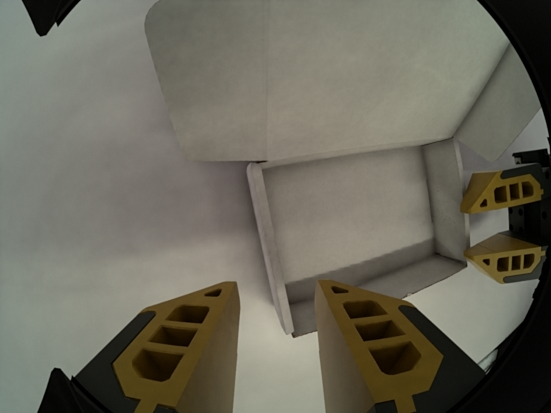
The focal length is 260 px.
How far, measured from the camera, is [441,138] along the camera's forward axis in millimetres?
154

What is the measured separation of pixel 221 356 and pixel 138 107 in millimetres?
167

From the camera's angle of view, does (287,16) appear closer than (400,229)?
Yes

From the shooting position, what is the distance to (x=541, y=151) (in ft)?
0.402

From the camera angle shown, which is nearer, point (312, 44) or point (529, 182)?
point (312, 44)

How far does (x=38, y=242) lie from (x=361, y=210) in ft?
0.846

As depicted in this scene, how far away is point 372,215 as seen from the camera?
18.4 cm

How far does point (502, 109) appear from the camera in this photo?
0.334 feet

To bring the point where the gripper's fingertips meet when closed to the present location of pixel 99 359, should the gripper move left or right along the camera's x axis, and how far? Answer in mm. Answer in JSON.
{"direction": "left", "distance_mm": 41}

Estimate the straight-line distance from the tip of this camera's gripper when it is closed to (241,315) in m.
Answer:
0.090

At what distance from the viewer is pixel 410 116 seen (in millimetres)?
124

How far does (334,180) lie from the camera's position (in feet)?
0.583

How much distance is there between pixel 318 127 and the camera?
0.117 m

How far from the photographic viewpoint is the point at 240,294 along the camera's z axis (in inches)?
6.72

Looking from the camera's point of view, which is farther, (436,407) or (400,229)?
(400,229)

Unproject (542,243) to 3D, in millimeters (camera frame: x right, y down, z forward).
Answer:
(196, 27, 113)

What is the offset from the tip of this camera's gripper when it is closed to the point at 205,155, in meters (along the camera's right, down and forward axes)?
(-0.032, -0.056, 0.013)

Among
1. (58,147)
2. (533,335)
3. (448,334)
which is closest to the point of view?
(533,335)

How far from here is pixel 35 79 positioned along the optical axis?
0.444ft

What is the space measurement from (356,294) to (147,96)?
7.02 inches

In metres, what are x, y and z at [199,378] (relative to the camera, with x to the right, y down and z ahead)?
(-0.017, 0.038, 0.047)

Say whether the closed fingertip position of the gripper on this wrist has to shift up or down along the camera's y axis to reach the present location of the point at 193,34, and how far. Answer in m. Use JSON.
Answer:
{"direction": "up", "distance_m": 0.085}

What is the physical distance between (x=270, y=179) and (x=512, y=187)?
0.174 meters

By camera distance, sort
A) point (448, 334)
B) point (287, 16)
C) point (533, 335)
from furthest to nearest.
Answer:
point (448, 334)
point (287, 16)
point (533, 335)

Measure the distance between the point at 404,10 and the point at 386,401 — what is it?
117 mm

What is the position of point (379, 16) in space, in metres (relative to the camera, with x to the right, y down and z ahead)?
(0.038, -0.069, 0.070)

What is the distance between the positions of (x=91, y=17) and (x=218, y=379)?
276mm
